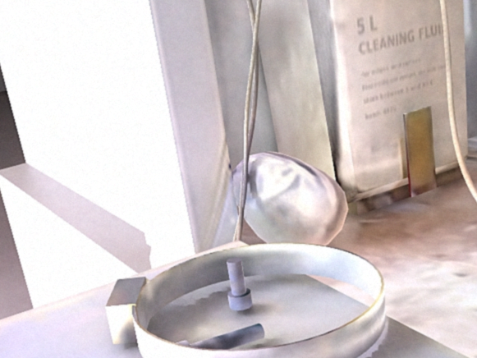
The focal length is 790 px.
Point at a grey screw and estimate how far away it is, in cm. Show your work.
Location: (237, 295)
Edge pixels: (233, 257), (241, 310)
Apparent size = √((241 - 233)² + (310 - 257)²) = 54 px
True size ≈ 1.8 cm
Depth = focal length · true size / apparent size = 790 · 1.8 / 54 = 26.3 cm
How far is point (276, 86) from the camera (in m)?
0.903
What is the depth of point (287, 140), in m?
0.925
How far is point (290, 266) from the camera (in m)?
0.285
